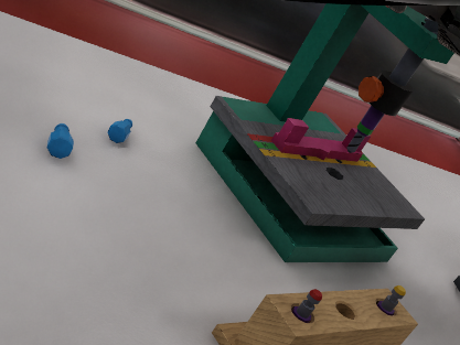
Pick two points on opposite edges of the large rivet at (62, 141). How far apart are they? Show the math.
True size: about 2.3 cm
Endpoints: (48, 136), (73, 145)
Size in pixels = sqrt((73 - 48)^2 + (145 - 136)^2) = 27 px
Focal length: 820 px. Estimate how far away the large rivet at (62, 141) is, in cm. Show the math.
Depth = focal length * true size / size in pixels = 820 * 2.3 / 27 = 69.9 cm
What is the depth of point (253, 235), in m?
0.762
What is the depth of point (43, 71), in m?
0.829
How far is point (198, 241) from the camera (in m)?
0.711
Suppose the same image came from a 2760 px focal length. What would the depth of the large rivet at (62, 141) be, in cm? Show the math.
Depth = focal length * true size / size in pixels = 2760 * 2.3 / 27 = 235.1 cm
